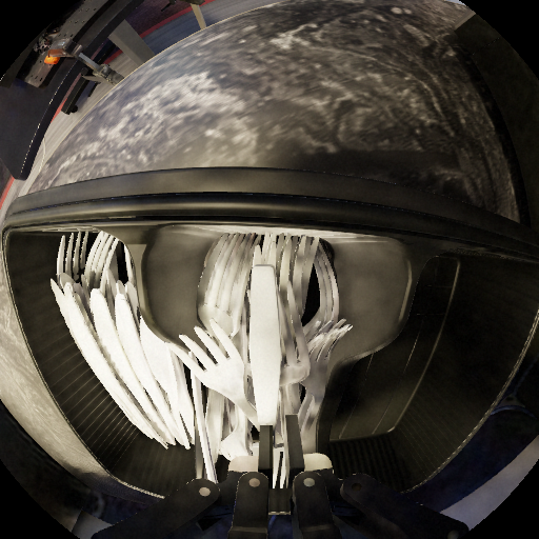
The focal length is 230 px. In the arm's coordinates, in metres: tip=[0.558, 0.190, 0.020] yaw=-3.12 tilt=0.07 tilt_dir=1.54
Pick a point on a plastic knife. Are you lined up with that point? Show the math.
Plastic knife: at (144, 371)
Where the gripper would land: (277, 395)
Gap right in the picture ≈ -0.074 m
Gap up in the picture ≈ 0.027 m
Picture right, in the arm's axes = (cos(yaw), sin(yaw)) = (cos(-3.12), sin(-3.12)) = (-1.000, -0.022)
Picture up, in the arm's axes = (-sin(yaw), cos(yaw)) = (0.022, -1.000)
Move = gap right * picture right + gap up * picture up = -0.074 * (-1.000, -0.022) + 0.027 * (0.022, -1.000) = (0.075, -0.025) m
New position = tip + move = (0.558, 0.190) + (0.075, -0.025) = (0.633, 0.165) m
Length of the move = sqrt(0.075^2 + (-0.025)^2) = 0.079 m
Lined up (within 0.02 m)? 0.079 >= 0.02, so no
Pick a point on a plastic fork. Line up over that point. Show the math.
Plastic fork: at (320, 366)
Where the gripper would land: (277, 395)
Gap right in the picture ≈ 0.025 m
Gap up in the picture ≈ 0.021 m
Picture right, in the arm's axes = (cos(yaw), sin(yaw)) = (cos(-3.12), sin(-3.12)) = (-1.000, -0.022)
Picture up, in the arm's axes = (-sin(yaw), cos(yaw)) = (0.022, -1.000)
Move = gap right * picture right + gap up * picture up = 0.025 * (-1.000, -0.022) + 0.021 * (0.022, -1.000) = (-0.025, -0.022) m
New position = tip + move = (0.558, 0.190) + (-0.025, -0.022) = (0.533, 0.168) m
Length of the move = sqrt((-0.025)^2 + (-0.022)^2) = 0.033 m
Lined up already (within 0.02 m)? 0.033 >= 0.02, so no
